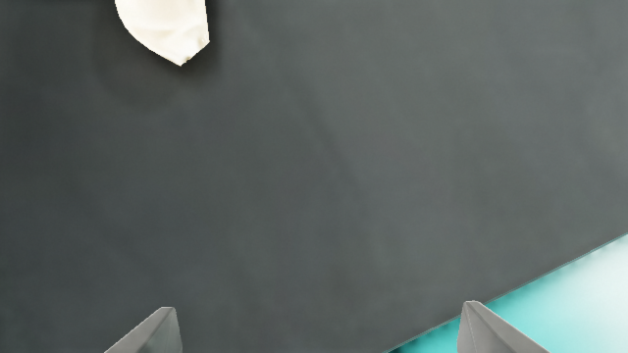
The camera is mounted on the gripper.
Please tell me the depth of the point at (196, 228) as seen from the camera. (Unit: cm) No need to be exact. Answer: 15 cm
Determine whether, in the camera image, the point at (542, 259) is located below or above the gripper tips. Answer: above
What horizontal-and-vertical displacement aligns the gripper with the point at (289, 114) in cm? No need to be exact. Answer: left by 1 cm / up by 3 cm
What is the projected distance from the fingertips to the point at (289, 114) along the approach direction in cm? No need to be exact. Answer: 6 cm
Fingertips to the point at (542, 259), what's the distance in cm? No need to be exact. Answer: 8 cm
